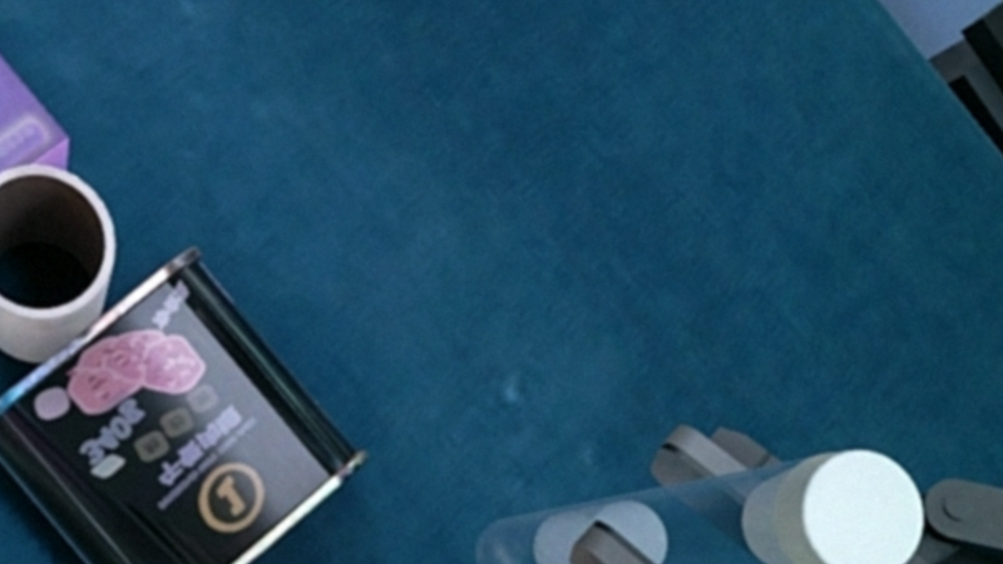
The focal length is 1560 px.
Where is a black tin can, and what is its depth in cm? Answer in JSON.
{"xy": [123, 420], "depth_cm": 50.5}
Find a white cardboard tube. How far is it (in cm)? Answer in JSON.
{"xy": [15, 328], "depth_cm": 48.3}
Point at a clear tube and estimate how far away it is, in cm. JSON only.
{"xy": [684, 529], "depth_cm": 28.6}
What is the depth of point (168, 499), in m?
0.51
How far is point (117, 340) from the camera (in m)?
0.51
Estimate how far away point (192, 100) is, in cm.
57.1
